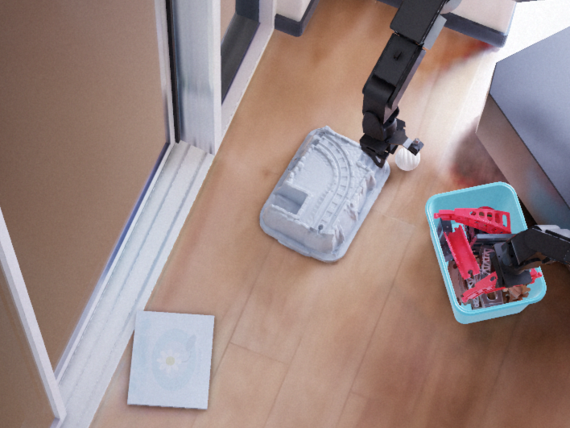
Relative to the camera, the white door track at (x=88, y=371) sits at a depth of 11.6 feet.
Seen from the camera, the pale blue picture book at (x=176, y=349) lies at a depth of 11.7 feet.
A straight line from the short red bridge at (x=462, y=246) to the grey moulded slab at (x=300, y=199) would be 1.3 feet long.
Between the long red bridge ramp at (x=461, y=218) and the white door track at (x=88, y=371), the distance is 3.1 feet.
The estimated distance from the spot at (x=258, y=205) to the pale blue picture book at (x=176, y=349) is 1.4 feet.
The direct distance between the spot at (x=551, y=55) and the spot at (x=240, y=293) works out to 3.1 feet.
